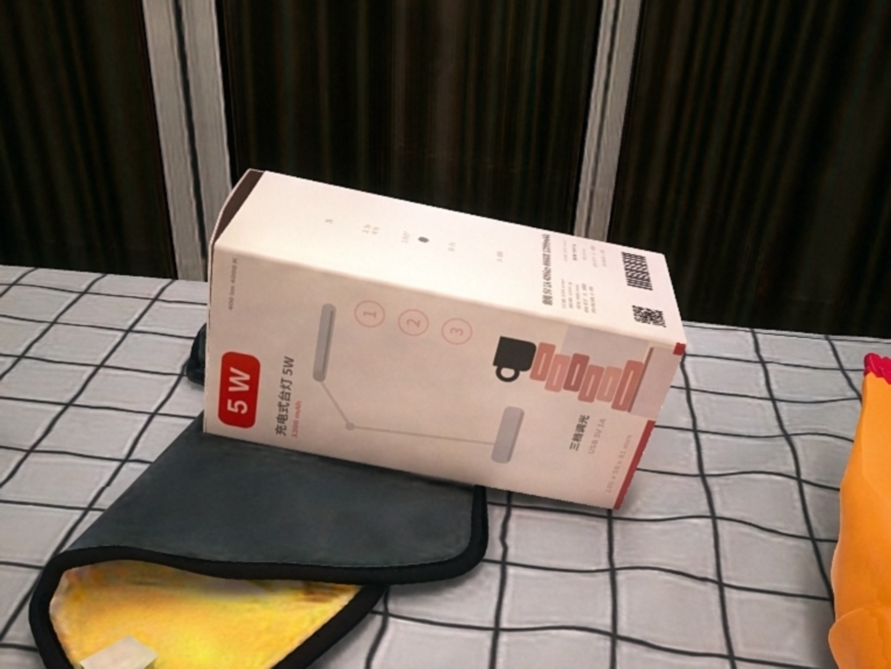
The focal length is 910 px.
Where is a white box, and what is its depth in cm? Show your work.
Pixel: (440, 304)
Opposite edges: (207, 296), (669, 388)
Size in the image = sqrt((669 - 207)^2 + (388 - 296)^2) = 471 px
True size: about 19.8 cm
Distance = focal length * true size / size in the image = 910 * 19.8 / 471 = 38.3 cm
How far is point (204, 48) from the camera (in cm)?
75.3
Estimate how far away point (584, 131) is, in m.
1.086
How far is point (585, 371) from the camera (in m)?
0.385
